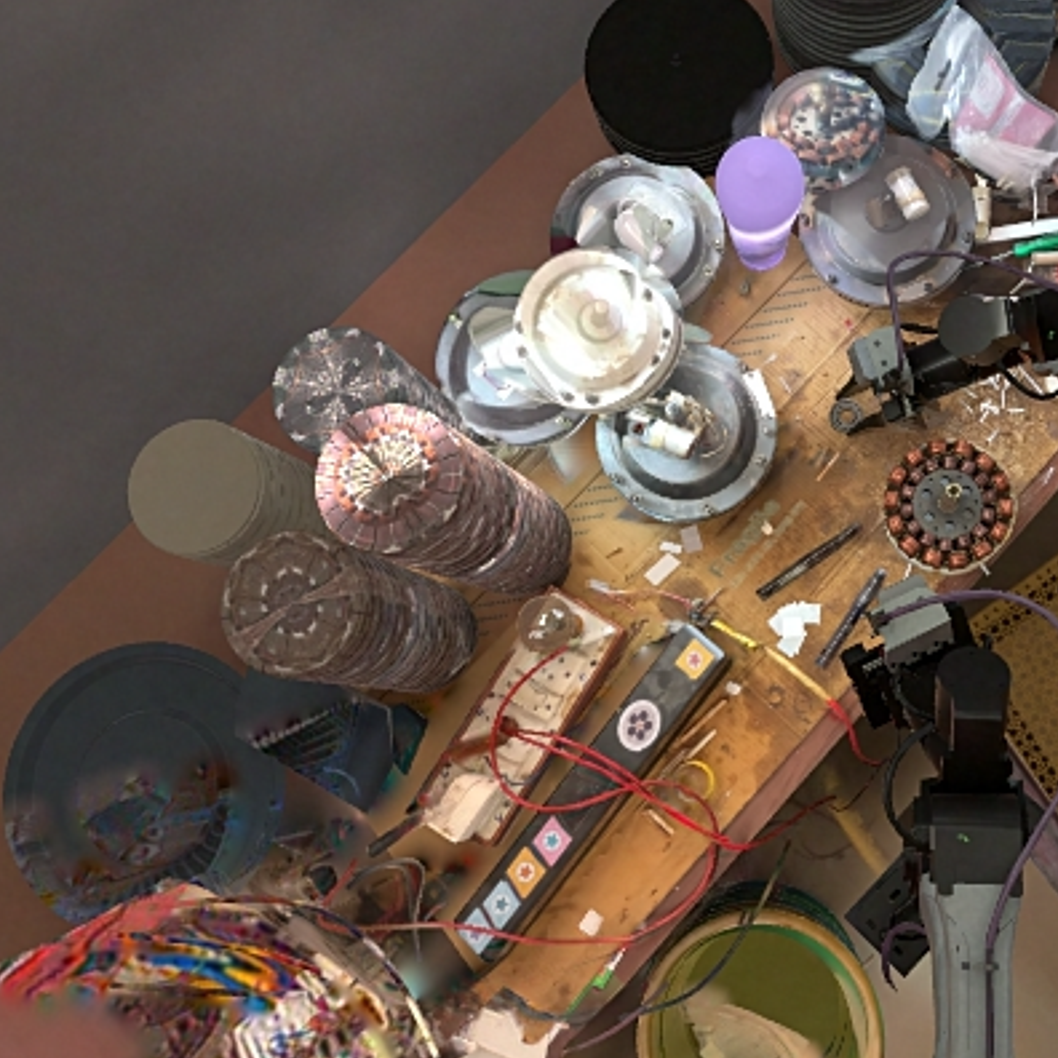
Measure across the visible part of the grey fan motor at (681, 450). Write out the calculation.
Actual size ~ 18.4 cm
Opposite edges: (625, 498), (763, 381)
Size in pixels = sqrt((763 - 625)**2 + (498 - 381)**2) = 181 px
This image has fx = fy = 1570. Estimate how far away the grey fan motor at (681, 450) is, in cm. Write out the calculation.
Depth = focal length * actual size / size in pixels = 1570 * 18.4 / 181 = 159.6 cm
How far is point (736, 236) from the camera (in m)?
1.557
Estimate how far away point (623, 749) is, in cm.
152.7
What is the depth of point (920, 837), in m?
1.191
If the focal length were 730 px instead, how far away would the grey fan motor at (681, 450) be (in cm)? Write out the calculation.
Depth = focal length * actual size / size in pixels = 730 * 18.4 / 181 = 74.2 cm
